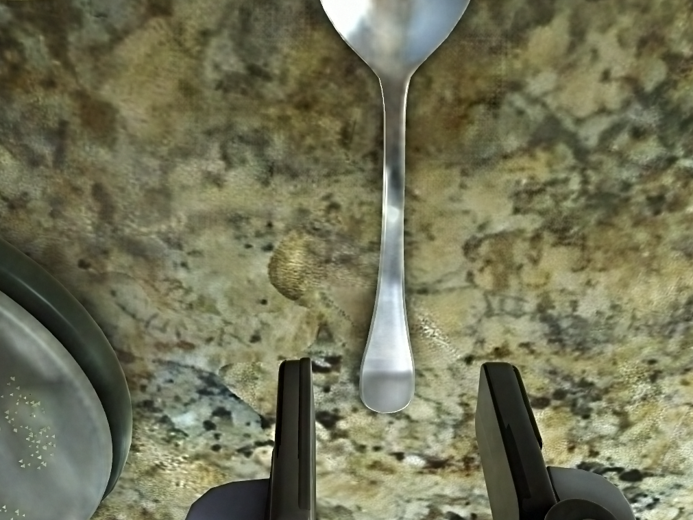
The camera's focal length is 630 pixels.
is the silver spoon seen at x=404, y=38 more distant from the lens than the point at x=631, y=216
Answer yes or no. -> No
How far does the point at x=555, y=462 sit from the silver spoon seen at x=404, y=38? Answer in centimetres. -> 18.5 cm
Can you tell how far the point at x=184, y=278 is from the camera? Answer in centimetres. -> 21.1 cm
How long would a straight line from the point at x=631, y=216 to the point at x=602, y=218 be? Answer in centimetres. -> 0.9 cm
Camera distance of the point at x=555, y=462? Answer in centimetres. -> 26.0 cm
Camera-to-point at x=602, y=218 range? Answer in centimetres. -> 19.8 cm
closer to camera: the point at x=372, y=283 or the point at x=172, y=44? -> The point at x=172, y=44
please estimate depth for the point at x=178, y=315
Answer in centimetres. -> 21.9 cm
